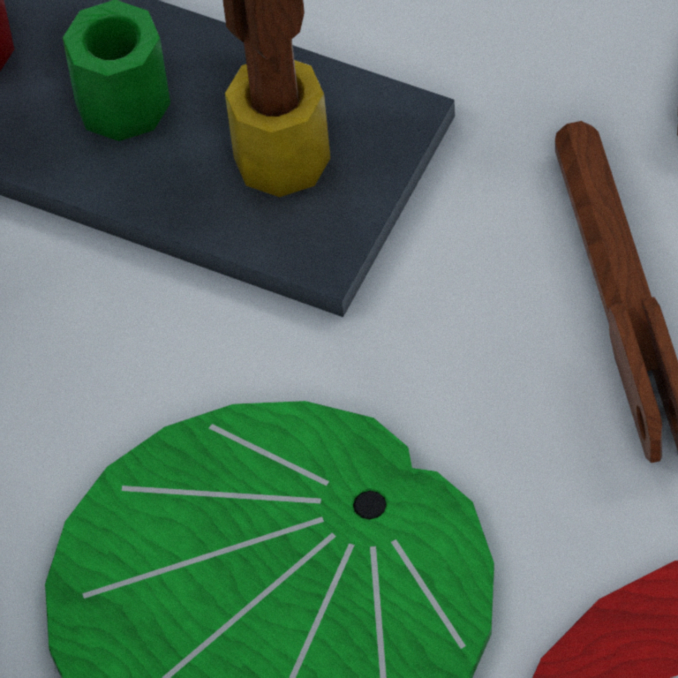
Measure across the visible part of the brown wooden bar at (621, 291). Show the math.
Real size ≈ 1.7 cm
Opposite edges: (600, 298), (647, 283)
Size in pixels = sqrt((647 - 600)^2 + (298 - 283)^2) = 49 px
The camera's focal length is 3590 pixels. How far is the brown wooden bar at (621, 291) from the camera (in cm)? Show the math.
Depth = focal length * real size / size in pixels = 3590 * 1.7 / 49 = 124.6 cm
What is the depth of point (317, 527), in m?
1.200
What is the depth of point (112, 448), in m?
1.227
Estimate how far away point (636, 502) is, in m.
1.208
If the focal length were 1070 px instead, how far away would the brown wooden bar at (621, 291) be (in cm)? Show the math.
Depth = focal length * real size / size in pixels = 1070 * 1.7 / 49 = 37.1 cm
